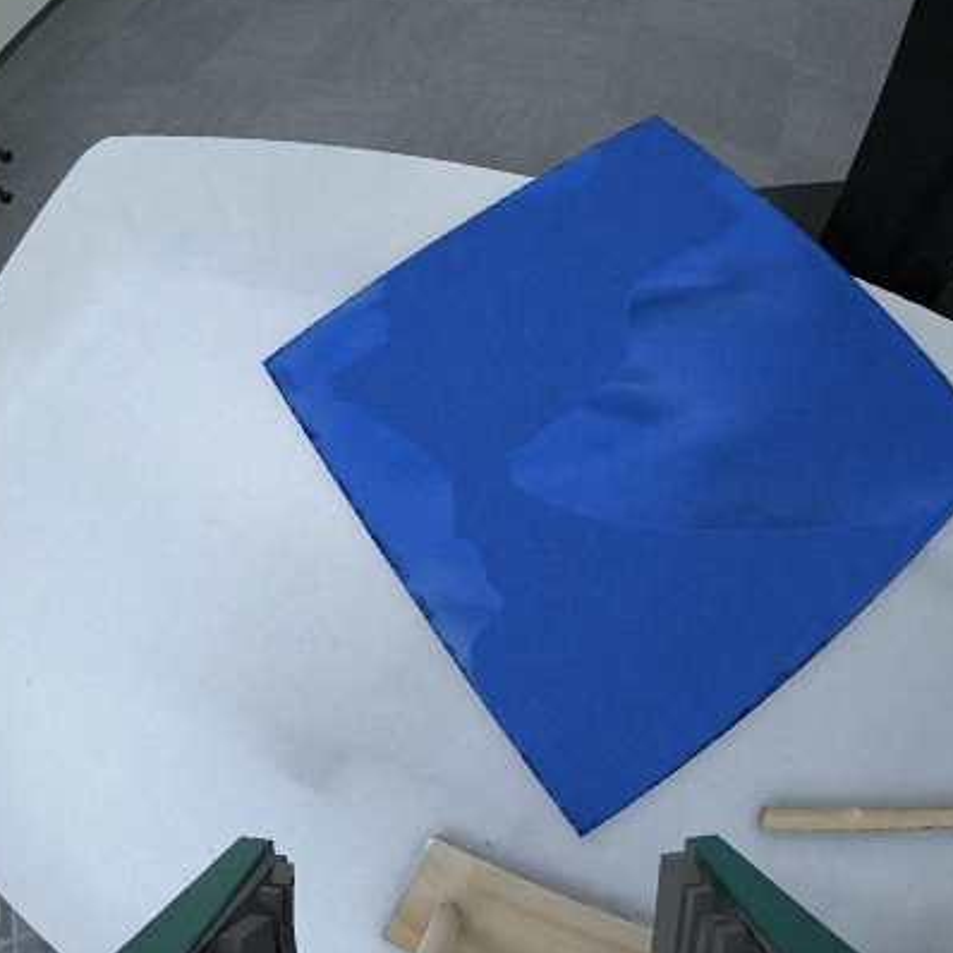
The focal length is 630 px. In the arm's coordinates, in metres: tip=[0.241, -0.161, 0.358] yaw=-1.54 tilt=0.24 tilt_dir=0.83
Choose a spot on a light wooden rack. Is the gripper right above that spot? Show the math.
Light wooden rack: pixel (477, 913)
Going straight down, the gripper lands at: (559, 726)
Error right in the picture ≈ -0.048 m
Error up in the picture ≈ -0.117 m
Picture right, in the arm's axes = (cos(yaw), sin(yaw)) = (cos(-1.54), sin(-1.54)) = (0.031, -1.000)
Picture up, in the arm's axes = (-sin(yaw), cos(yaw)) = (1.000, 0.031)
Move = error right * picture right + error up * picture up = -0.048 * (0.031, -1.000) + (-0.117) * (1.000, 0.031) = (-0.118, 0.044) m
Goal = tip + move = (0.241, -0.161) + (-0.118, 0.044) = (0.123, -0.117) m
Length of the move = sqrt((-0.118)^2 + 0.044^2) = 0.126 m
Lined up (within 0.02 m)? 0.126 >= 0.02, so no
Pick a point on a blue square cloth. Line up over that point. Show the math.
Blue square cloth: pixel (777, 441)
Going straight down, the gripper lands at: (559, 726)
Error right in the picture ≈ 0.149 m
Error up in the picture ≈ 0.170 m
Picture right, in the arm's axes = (cos(yaw), sin(yaw)) = (cos(-1.54), sin(-1.54)) = (0.031, -1.000)
Picture up, in the arm's axes = (-sin(yaw), cos(yaw)) = (1.000, 0.031)
Move = error right * picture right + error up * picture up = 0.149 * (0.031, -1.000) + 0.170 * (1.000, 0.031) = (0.175, -0.144) m
Goal = tip + move = (0.241, -0.161) + (0.175, -0.144) = (0.416, -0.305) m
Length of the move = sqrt(0.175^2 + (-0.144)^2) = 0.227 m
Lined up before moving (within 0.02 m)? 0.227 >= 0.02, so no
